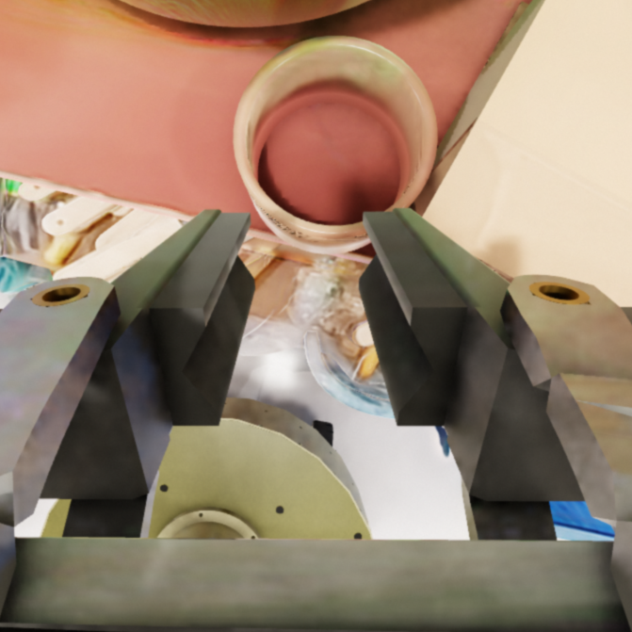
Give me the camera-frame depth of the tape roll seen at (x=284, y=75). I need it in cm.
17.5
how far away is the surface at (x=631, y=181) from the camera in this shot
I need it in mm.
126
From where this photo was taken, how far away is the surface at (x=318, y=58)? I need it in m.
0.173
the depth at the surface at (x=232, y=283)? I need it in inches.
3.7
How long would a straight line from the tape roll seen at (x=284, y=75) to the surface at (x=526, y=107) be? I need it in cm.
10.1
